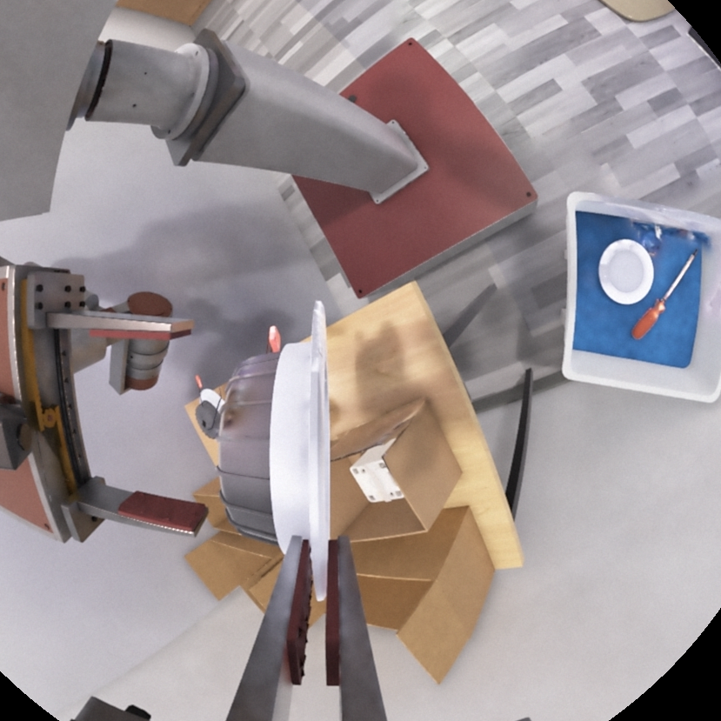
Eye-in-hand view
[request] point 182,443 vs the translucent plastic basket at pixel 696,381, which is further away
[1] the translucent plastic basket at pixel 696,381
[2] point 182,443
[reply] 2
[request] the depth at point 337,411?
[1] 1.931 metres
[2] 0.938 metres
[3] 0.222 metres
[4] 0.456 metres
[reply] 4
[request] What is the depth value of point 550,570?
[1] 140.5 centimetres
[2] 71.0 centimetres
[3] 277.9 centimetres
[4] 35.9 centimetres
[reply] 4
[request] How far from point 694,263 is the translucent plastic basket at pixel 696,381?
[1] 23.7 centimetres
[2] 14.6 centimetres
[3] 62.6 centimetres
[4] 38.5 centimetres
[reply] 1
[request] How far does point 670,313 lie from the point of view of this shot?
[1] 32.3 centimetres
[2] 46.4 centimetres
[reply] 2
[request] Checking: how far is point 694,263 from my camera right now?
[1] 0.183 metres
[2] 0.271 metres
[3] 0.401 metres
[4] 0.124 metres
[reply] 3
